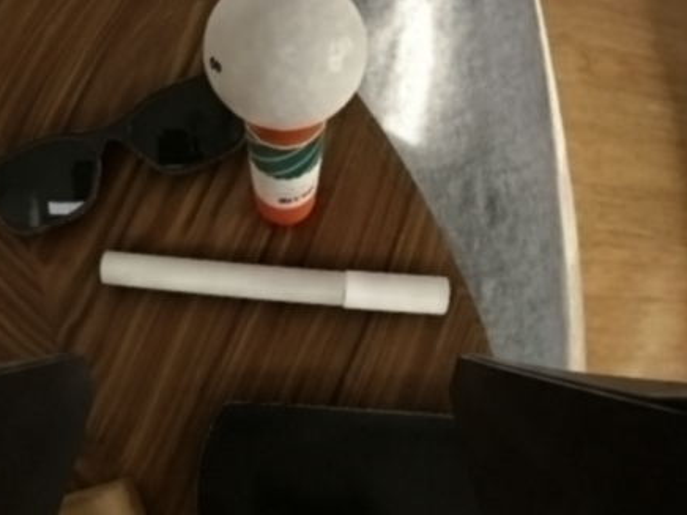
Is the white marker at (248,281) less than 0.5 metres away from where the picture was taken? Yes
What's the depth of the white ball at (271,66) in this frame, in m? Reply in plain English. In camera coordinates, the white ball at (271,66) has a depth of 0.130 metres.
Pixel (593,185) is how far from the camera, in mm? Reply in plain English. The estimated depth of pixel (593,185) from the camera is 1358 millimetres.
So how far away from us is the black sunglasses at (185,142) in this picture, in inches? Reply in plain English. The z-distance from the camera to the black sunglasses at (185,142) is 9.9 inches.
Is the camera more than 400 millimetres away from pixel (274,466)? No
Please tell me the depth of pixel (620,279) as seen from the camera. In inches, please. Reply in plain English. The camera is separated from pixel (620,279) by 51.3 inches.
